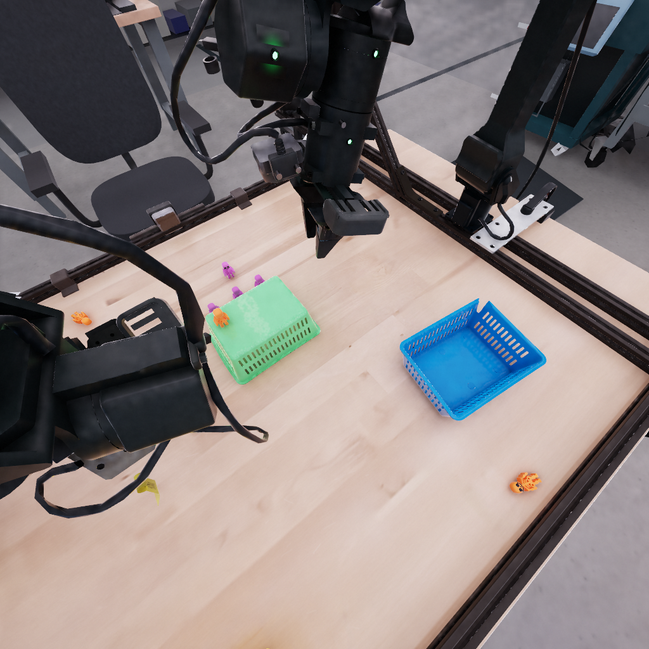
Q: Please tell me the depth of the spot at [241, 644] as seen from the camera. Round it.
A: Somewhere near 28 centimeters.
Q: Please tell me the depth of the green basket at [257, 312] as seen from the camera. Round it.
A: Somewhere near 41 centimeters.
Q: Please tell me the depth of the spot at [620, 295] as seen from the camera. Round it.
A: Somewhere near 47 centimeters.
Q: Please tell me the depth of the spot at [350, 630] as seen from the camera. Round it.
A: Somewhere near 28 centimeters.
Q: Please tell me the depth of the blue basket at [462, 386] as seen from the camera. Round it.
A: Somewhere near 40 centimeters.
